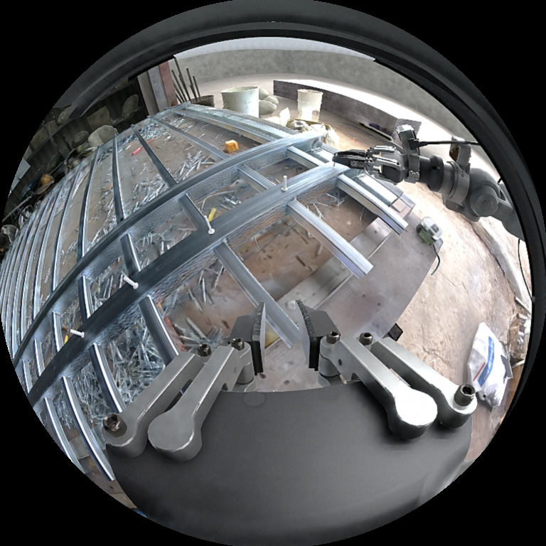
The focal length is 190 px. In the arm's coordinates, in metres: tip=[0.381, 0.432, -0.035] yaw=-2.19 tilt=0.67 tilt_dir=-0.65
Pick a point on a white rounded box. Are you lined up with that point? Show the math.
White rounded box: at (429, 234)
Where the gripper would land if it went straight down: (278, 324)
Gap right in the picture ≈ 0.347 m
Gap up in the picture ≈ 0.159 m
Picture right, in the arm's axes = (cos(yaw), sin(yaw)) = (cos(-2.19), sin(-2.19)) = (-0.580, -0.814)
Picture up, in the arm's axes = (-sin(yaw), cos(yaw)) = (0.814, -0.580)
Move = gap right * picture right + gap up * picture up = 0.347 * (-0.580, -0.814) + 0.159 * (0.814, -0.580) = (-0.072, -0.375) m
Target = tip + move = (0.381, 0.432) + (-0.072, -0.375) = (0.309, 0.057) m
Length of the move = sqrt((-0.072)^2 + (-0.375)^2) = 0.382 m
Lined up (within 0.02 m)? 0.382 >= 0.02, so no
